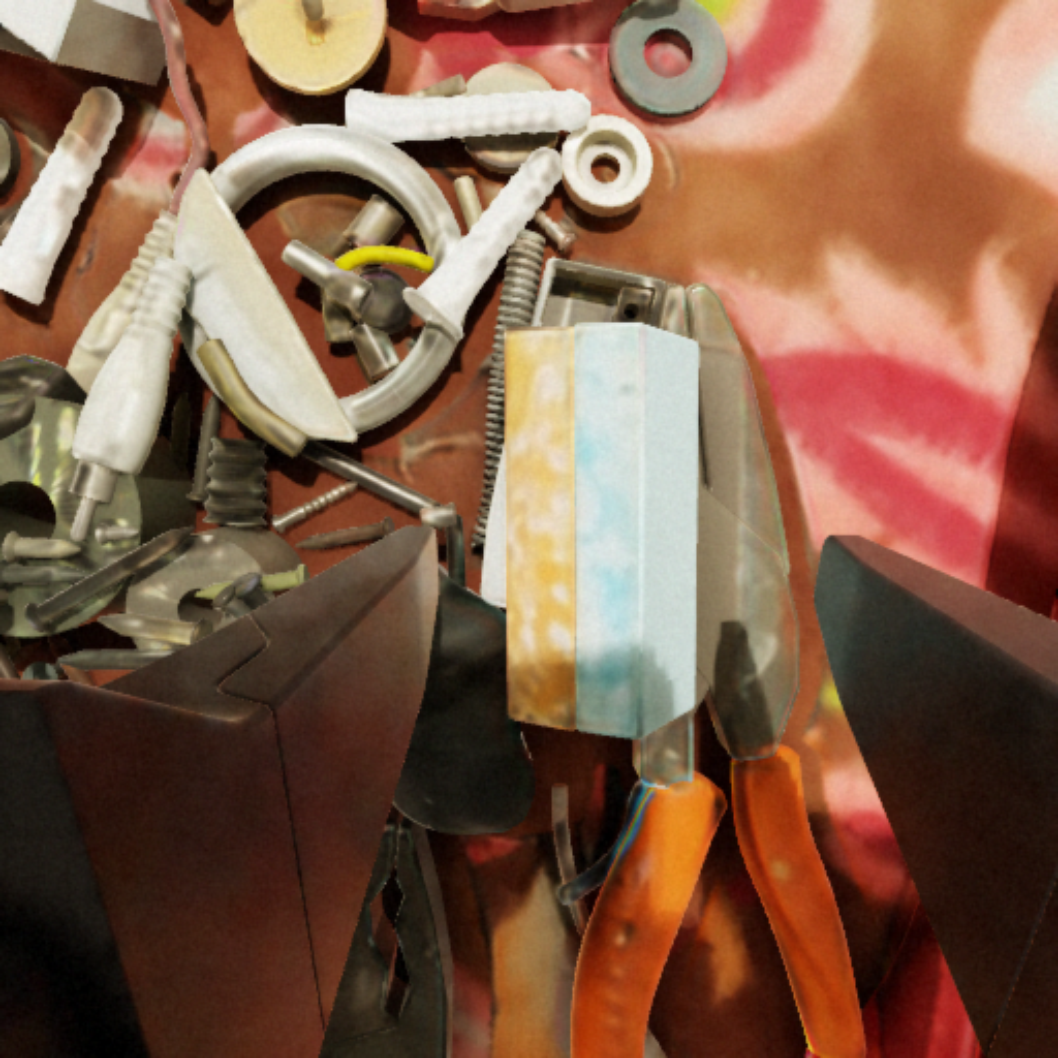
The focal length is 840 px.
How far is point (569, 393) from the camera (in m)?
0.13
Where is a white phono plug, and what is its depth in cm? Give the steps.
Pixel: (141, 379)
Opposite edges: (73, 538), (182, 264)
Span in the image = sqrt((182 - 73)^2 + (538 - 264)^2) = 295 px
Physical span: about 5.0 cm
Depth = focal length * physical span / span in the image = 840 * 5.0 / 295 = 14.2 cm
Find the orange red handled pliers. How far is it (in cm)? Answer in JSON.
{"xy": [666, 835], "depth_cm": 15.6}
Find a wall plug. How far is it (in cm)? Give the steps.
Pixel: (34, 230)
Opposite edges: (12, 293), (103, 87)
Span in the image = sqrt((103 - 12)^2 + (293 - 87)^2) = 225 px
Physical span: about 4.1 cm
Depth = focal length * physical span / span in the image = 840 * 4.1 / 225 = 15.3 cm
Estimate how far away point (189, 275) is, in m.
0.15
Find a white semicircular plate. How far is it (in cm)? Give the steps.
Pixel: (275, 346)
Opposite edges: (179, 211), (313, 437)
Span in the image = sqrt((313 - 179)^2 + (437 - 211)^2) = 263 px
Physical span: about 4.6 cm
Depth = focal length * physical span / span in the image = 840 * 4.6 / 263 = 14.7 cm
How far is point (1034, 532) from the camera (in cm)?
16.3
